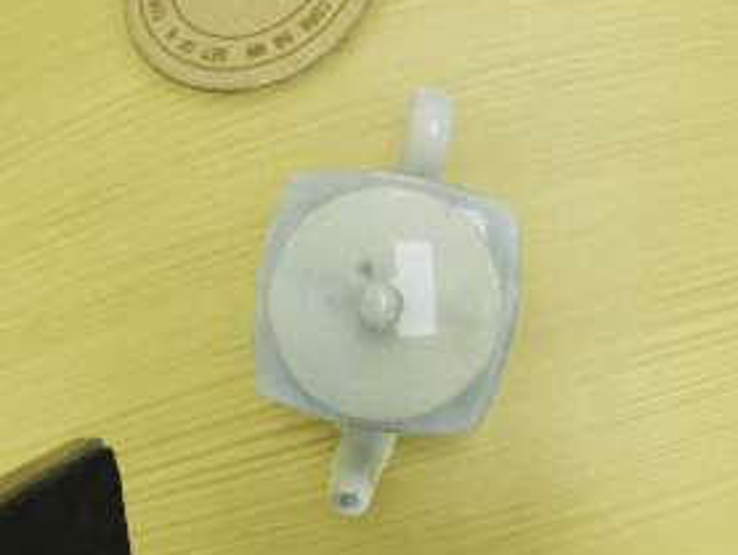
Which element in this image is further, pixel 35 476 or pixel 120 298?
pixel 120 298

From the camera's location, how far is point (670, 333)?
8.56 inches

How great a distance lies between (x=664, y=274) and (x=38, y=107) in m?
0.246

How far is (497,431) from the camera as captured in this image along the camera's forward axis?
222 millimetres

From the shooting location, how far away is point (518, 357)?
0.223 metres

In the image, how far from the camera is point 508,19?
0.228 meters

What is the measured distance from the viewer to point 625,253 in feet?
0.723

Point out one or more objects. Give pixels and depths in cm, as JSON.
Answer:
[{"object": "teapot lid", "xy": [349, 293], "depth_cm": 15.4}]

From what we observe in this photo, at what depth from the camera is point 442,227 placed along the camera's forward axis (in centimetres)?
15.5

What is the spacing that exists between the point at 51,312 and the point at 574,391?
0.643ft

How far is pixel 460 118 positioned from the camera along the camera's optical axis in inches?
8.97

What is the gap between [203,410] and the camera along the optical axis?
233 millimetres

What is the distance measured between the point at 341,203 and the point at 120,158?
0.402ft

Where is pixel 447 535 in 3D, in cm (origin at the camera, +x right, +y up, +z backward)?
(2.6, -9.0, -22.3)

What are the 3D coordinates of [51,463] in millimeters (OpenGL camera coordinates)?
(-37, -19, -69)

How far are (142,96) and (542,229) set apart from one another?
0.506ft
